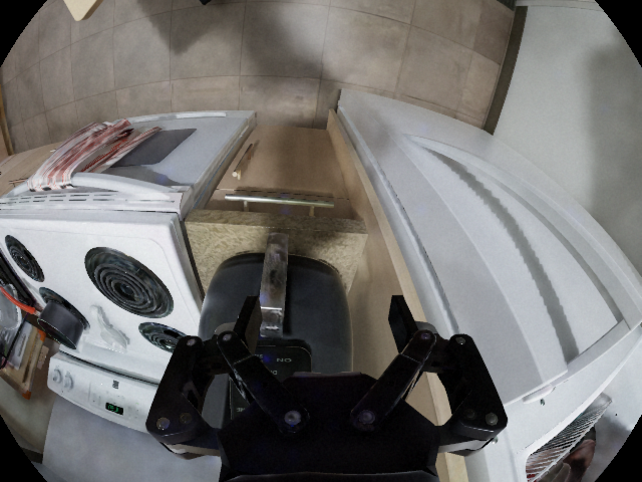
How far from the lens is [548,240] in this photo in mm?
236

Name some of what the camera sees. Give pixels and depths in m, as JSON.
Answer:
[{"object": "wooden cabinet door", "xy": [315, 166], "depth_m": 0.679}, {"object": "red striped dish towel", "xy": [83, 155], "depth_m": 0.349}, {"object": "stove coil", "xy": [130, 288], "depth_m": 0.415}, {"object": "fridge door", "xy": [478, 227], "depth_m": 0.216}, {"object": "saucepan", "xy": [69, 328], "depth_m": 0.451}]

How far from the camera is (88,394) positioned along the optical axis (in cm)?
47.1

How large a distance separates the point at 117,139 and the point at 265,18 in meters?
0.748

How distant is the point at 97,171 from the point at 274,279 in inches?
20.30

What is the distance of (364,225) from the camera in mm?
433

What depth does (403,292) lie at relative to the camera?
0.272 m

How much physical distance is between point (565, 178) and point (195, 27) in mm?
1632

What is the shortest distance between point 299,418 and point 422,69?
1.280 metres

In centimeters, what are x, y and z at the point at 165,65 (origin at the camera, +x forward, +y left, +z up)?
(80.1, 71.9, 80.7)

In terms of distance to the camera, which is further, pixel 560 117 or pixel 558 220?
pixel 560 117

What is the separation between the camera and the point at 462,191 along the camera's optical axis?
0.277 metres

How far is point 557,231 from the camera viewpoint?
13.3 cm

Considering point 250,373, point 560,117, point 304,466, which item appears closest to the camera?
point 304,466

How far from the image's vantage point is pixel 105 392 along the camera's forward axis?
500 millimetres

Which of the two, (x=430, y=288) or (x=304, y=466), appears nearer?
(x=304, y=466)

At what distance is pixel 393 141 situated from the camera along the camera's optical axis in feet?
1.259

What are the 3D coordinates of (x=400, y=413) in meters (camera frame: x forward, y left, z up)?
(0.076, -0.030, -0.065)
